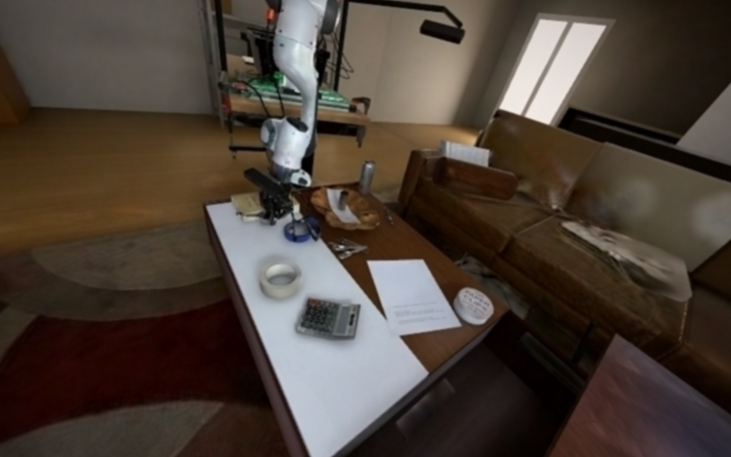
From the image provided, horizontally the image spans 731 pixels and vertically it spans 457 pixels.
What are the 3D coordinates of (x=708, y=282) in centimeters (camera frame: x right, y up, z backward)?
(156.1, -25.0, -113.5)

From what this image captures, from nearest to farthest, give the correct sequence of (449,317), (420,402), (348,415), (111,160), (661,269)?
1. (348,415)
2. (420,402)
3. (449,317)
4. (661,269)
5. (111,160)

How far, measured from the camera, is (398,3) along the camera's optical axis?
48.36 inches

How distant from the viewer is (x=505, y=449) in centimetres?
66.0

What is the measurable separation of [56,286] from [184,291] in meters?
0.434

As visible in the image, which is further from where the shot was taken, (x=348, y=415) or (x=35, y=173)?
(x=35, y=173)

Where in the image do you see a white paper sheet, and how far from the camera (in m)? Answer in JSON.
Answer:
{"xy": [422, 312], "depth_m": 0.743}

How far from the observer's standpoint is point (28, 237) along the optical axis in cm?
119.4

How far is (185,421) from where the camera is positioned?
76.7cm

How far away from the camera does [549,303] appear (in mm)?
1164

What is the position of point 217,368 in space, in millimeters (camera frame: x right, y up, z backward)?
(-505, -483, -897)

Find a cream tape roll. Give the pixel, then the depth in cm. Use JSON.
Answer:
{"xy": [287, 293], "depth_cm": 68.3}

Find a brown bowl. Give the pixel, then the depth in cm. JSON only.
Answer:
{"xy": [372, 218], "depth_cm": 103.4}

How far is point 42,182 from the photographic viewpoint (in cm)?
151.5

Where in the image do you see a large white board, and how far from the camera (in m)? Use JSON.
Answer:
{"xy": [364, 366], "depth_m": 0.587}

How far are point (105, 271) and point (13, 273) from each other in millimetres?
278

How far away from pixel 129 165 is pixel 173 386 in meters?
1.695

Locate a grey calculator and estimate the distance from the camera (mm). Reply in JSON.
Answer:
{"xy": [327, 327], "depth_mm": 629}

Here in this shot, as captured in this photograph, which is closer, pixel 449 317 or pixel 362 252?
pixel 449 317

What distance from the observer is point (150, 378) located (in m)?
0.838

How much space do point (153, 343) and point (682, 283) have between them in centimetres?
202.8

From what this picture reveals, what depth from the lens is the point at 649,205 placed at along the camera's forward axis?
1.245 m
